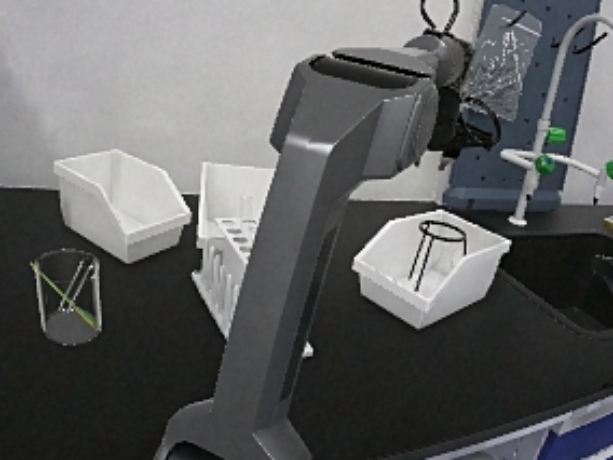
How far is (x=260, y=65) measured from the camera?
43.25 inches

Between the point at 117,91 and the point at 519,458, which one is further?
the point at 117,91

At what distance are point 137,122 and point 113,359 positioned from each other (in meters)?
0.59

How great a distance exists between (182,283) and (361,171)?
56.2 centimetres

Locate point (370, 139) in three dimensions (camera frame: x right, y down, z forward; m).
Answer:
(0.038, -0.055, 0.317)

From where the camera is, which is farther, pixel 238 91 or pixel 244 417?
pixel 238 91

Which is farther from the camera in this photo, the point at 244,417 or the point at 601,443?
the point at 601,443

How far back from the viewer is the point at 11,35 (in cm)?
90.9

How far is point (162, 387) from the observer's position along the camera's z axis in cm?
59.4

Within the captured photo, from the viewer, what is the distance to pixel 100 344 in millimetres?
644

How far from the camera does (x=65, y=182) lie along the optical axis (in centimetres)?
87.7

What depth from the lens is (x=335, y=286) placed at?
884 millimetres

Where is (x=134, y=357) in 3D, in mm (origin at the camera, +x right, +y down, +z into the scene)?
(-220, 159, 635)

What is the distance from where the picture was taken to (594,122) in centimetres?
147.4

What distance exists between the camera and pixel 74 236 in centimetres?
89.4

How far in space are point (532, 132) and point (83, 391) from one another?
1.28m

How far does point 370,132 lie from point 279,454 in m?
0.20
